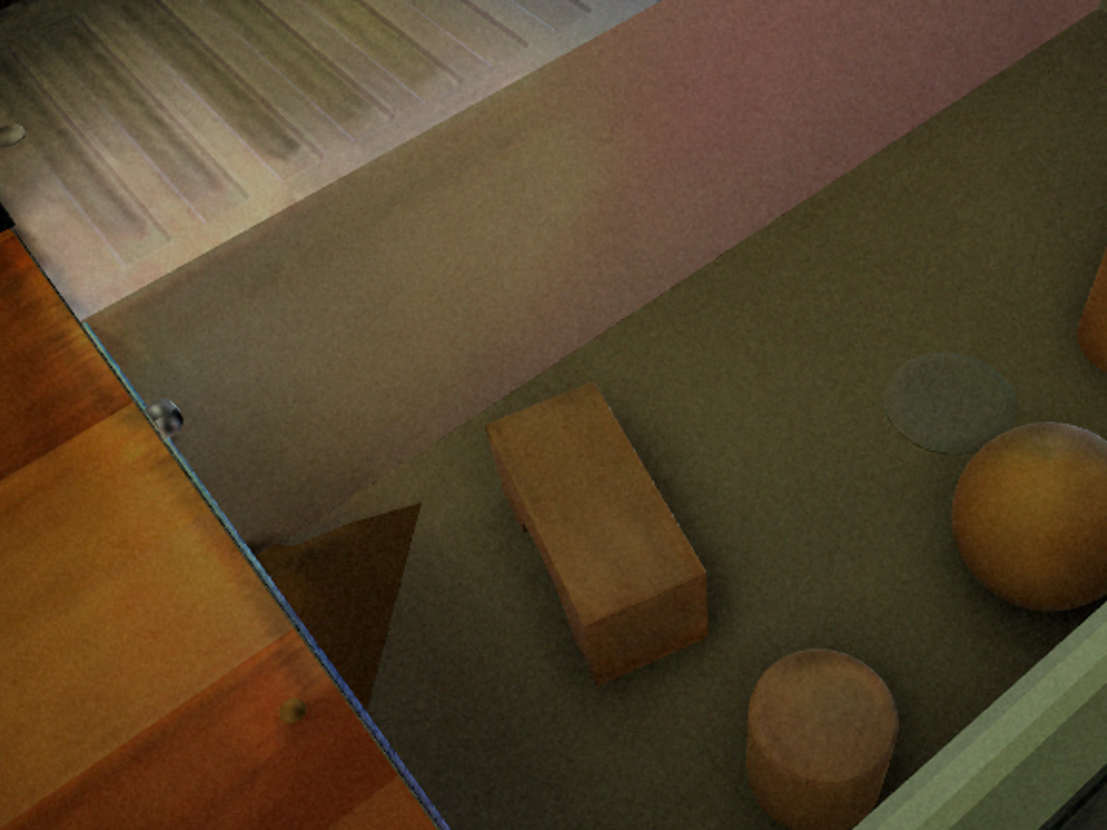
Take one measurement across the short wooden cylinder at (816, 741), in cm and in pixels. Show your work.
Real size ≈ 2.8 cm
Opposite edges: (748, 738), (895, 746)
Size in pixels = √((895 − 748)² + (746 − 738)²) = 147 px
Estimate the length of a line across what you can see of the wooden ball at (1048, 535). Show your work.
Real size ≈ 4.1 cm
Opposite edges: (1048, 422), (1048, 610)
Size in pixels = 610 − 422 = 188 px
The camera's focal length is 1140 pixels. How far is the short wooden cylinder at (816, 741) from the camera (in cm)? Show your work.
Depth = focal length × real size ÷ size in pixels = 1140 × 2.8 ÷ 147 = 21.7 cm
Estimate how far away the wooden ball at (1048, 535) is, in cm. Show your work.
Depth = focal length × real size ÷ size in pixels = 1140 × 4.1 ÷ 188 = 24.9 cm
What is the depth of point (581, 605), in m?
0.24
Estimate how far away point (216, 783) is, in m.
0.16
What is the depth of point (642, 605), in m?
0.24
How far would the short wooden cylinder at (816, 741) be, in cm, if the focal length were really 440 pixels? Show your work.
Depth = focal length × real size ÷ size in pixels = 440 × 2.8 ÷ 147 = 8.4 cm
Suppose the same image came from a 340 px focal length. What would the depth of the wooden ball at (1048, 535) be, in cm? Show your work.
Depth = focal length × real size ÷ size in pixels = 340 × 4.1 ÷ 188 = 7.4 cm
